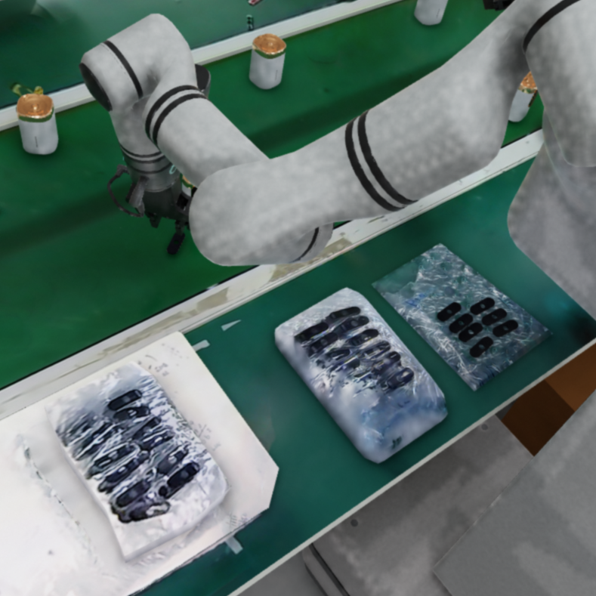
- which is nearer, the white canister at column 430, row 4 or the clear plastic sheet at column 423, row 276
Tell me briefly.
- The clear plastic sheet.
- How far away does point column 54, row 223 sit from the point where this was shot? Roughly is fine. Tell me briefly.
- Approximately 106cm.
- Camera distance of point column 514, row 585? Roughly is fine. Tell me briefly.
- 101cm.
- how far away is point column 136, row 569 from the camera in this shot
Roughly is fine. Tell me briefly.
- 81cm, roughly.
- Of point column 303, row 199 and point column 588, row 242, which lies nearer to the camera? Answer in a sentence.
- That would be point column 303, row 199.
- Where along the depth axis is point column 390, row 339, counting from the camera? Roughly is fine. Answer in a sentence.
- I'd say 97cm.
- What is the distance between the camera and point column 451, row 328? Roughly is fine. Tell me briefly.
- Looks like 103cm.
